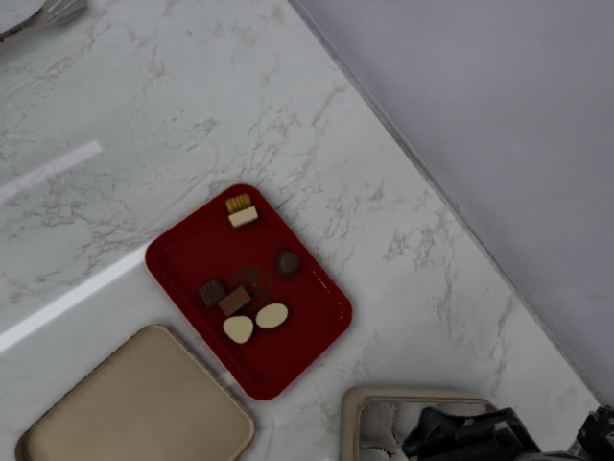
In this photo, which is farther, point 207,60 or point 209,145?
point 207,60

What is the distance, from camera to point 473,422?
0.878 ft

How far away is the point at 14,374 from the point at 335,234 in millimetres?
406

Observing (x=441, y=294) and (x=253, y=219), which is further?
(x=441, y=294)

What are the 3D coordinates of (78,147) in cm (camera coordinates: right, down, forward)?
(-29.8, -10.8, 42.5)

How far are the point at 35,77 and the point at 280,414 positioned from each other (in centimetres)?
54.2

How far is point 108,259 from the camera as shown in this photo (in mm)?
402

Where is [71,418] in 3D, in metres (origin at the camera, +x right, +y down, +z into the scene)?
(-0.259, 0.206, 0.359)

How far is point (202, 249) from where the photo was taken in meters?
0.423

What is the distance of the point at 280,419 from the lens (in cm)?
39.9

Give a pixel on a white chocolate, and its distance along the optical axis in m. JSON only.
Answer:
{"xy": [234, 327], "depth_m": 0.394}

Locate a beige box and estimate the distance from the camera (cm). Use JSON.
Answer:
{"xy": [349, 443], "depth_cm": 37.1}

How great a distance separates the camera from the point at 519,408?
46.1 cm

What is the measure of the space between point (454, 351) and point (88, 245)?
0.504 meters

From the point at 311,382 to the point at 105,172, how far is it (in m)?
0.380

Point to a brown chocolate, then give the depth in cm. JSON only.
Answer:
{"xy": [231, 305], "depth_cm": 40.0}

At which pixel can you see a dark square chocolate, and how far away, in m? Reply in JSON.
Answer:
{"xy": [209, 291], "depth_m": 0.398}

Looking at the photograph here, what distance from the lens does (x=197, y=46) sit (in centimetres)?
49.1

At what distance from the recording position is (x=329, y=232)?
18.31 inches

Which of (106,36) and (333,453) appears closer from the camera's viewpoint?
(333,453)

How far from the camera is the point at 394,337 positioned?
449mm
